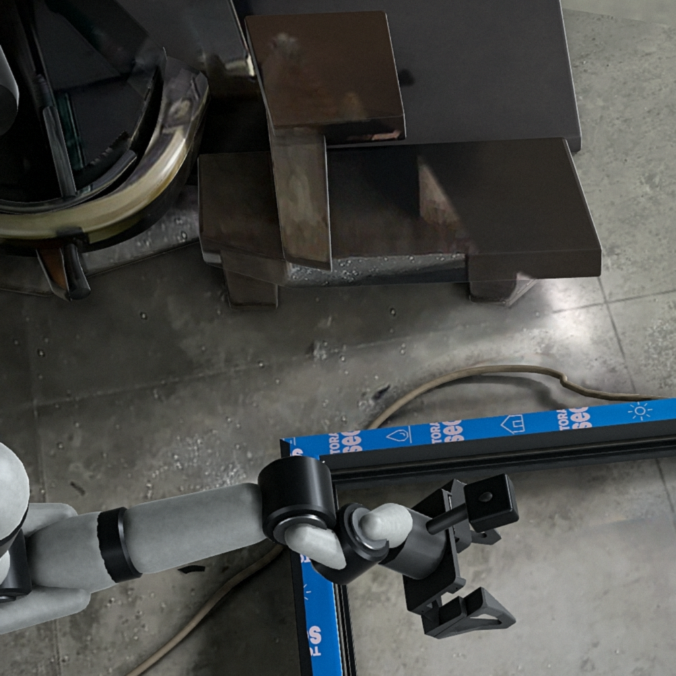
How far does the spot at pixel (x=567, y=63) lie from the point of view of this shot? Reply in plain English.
The spot at pixel (x=567, y=63) sits about 2.57m away.
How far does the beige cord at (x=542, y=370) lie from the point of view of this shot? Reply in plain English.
The beige cord at (x=542, y=370) sits about 2.28m away.
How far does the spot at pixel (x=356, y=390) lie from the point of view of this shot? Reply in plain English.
The spot at pixel (x=356, y=390) sits about 2.31m away.
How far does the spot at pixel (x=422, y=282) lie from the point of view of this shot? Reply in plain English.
The spot at pixel (x=422, y=282) sits about 2.35m away.
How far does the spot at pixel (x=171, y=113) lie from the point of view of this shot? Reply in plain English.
The spot at pixel (x=171, y=113) sits about 2.49m away.
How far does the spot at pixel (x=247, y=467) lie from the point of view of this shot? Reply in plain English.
The spot at pixel (x=247, y=467) sits about 2.25m away.
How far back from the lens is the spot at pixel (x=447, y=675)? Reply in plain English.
Somewhere near 2.07m.
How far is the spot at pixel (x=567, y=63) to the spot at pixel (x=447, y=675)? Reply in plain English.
Around 0.88m, point to point.
